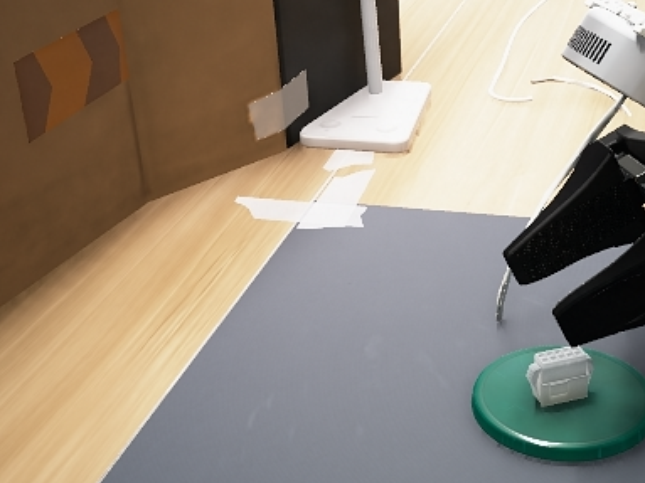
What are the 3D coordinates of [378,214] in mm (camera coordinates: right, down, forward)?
(37, -18, 755)

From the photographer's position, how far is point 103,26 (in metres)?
0.724

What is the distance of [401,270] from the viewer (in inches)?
26.96

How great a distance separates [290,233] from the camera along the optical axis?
0.740m

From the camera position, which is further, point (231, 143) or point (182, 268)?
point (231, 143)

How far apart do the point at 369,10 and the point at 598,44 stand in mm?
451

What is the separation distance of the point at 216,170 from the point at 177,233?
89 mm

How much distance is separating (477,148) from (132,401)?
1.209 feet

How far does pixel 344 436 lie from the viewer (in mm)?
543

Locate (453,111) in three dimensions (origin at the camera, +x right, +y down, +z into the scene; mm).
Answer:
(106, -105, 912)

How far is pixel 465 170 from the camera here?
31.83 inches

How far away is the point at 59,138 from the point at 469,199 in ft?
0.899

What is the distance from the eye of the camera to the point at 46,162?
69.5 centimetres

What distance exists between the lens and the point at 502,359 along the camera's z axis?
0.579 metres

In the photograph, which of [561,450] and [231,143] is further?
[231,143]

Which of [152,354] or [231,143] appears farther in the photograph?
[231,143]

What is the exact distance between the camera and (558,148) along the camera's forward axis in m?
0.831
